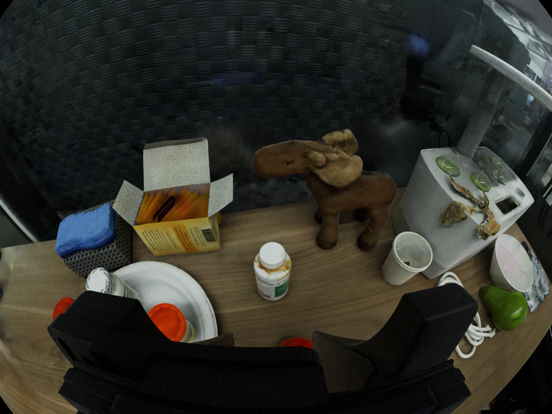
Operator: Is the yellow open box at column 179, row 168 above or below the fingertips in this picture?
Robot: above
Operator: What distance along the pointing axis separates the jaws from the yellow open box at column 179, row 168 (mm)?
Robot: 224
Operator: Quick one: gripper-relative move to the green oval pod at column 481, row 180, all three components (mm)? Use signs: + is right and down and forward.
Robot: (291, -91, 116)
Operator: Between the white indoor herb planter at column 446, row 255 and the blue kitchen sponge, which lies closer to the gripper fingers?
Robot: white indoor herb planter
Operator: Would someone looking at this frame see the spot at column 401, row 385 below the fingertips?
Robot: yes
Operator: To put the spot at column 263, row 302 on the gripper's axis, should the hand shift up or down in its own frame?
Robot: down
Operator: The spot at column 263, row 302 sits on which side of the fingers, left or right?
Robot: left
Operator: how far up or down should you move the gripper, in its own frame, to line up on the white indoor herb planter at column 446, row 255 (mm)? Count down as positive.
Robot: 13
